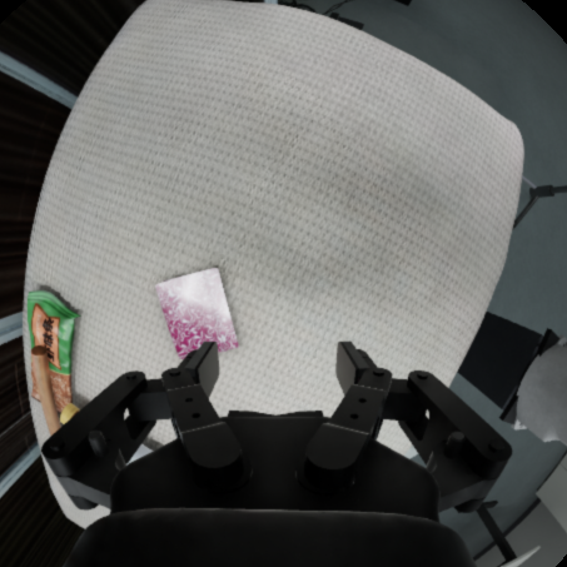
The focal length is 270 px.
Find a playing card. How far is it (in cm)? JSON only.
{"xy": [227, 324], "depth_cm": 27.1}
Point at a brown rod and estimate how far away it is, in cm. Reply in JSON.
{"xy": [36, 354], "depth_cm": 24.9}
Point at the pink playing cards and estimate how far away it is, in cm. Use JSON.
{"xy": [173, 294], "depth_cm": 26.4}
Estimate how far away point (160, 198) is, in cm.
25.1
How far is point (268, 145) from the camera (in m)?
0.240
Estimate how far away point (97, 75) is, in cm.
20.5
